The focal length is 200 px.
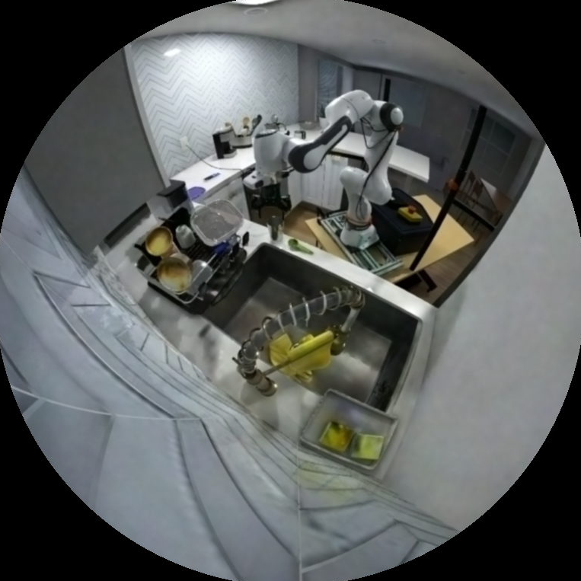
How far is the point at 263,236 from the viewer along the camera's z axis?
0.87 metres

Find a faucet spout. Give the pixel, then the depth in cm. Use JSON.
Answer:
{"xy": [355, 305], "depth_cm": 27.9}

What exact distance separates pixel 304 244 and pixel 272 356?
18.93 inches

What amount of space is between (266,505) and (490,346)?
1.510 feet

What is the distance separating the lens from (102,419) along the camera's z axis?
0.217ft

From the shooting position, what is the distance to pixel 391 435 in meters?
0.41

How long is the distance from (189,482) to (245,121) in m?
2.27

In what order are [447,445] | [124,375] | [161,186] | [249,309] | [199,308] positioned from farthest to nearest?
1. [249,309]
2. [199,308]
3. [161,186]
4. [447,445]
5. [124,375]

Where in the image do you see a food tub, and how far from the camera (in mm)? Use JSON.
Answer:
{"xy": [213, 228], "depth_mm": 622}

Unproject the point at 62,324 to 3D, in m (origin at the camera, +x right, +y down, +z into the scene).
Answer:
(-0.199, 0.029, 0.094)

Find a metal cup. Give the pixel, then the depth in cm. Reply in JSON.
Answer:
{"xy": [274, 230], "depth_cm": 77.2}

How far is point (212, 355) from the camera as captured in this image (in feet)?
1.92

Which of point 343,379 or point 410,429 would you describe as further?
point 343,379

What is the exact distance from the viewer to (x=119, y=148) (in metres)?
0.29

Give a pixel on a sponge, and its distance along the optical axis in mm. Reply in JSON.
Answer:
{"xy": [373, 443], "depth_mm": 403}

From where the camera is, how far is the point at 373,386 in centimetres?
73.1

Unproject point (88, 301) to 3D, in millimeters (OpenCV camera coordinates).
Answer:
(-298, 16, 195)

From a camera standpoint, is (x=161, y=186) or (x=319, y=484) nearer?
(x=319, y=484)

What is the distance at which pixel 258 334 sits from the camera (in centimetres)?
22.4

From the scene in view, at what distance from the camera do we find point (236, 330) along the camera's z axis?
89.1 cm

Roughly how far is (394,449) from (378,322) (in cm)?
52.5
